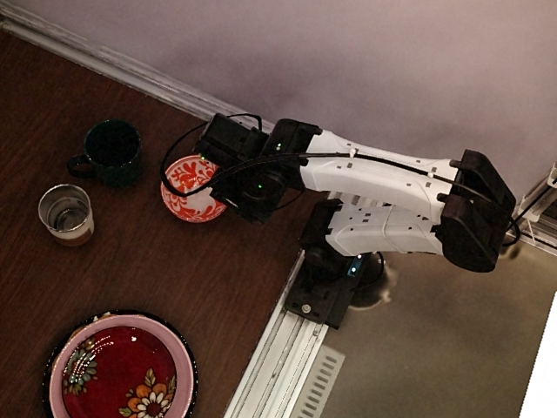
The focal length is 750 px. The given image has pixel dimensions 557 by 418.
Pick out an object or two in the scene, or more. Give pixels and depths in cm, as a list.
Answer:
- dark teal mug (124,161): 125.2 cm
- cup (57,211): 119.0 cm

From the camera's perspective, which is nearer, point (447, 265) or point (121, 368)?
point (121, 368)

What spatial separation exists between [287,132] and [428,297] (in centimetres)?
43.9

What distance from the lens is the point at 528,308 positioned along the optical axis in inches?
47.83

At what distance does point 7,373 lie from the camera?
1.111m

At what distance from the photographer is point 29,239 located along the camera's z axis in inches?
46.99

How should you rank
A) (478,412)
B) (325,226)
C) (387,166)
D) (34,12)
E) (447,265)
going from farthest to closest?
1. (34,12)
2. (447,265)
3. (478,412)
4. (325,226)
5. (387,166)

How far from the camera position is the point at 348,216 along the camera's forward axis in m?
1.036

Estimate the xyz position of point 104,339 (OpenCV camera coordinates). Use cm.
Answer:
(-25.1, 18.8, 108.5)

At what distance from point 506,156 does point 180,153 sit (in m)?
0.529

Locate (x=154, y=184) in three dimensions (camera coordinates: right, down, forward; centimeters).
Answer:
(-20.6, -4.1, 124.8)

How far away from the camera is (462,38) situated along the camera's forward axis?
3.127 feet

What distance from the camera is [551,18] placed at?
862 millimetres

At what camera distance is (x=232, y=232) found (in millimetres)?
1226

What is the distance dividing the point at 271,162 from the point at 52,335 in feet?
1.569

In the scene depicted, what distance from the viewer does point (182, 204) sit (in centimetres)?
122.1

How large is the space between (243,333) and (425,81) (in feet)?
1.533

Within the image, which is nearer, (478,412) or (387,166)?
(387,166)
